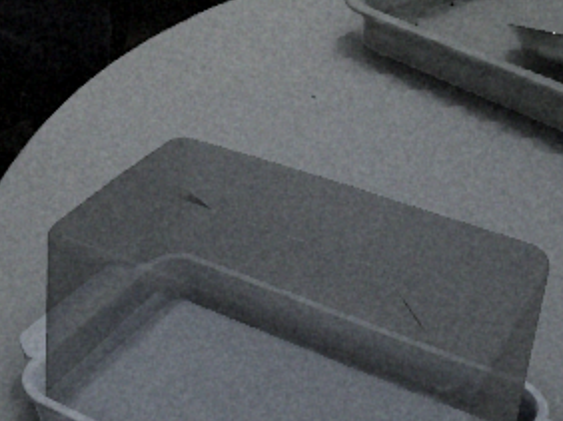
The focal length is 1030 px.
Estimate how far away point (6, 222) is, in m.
0.446
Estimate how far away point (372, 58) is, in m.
0.606
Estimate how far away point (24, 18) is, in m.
1.458
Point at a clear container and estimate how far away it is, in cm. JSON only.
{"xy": [380, 342], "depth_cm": 26.5}
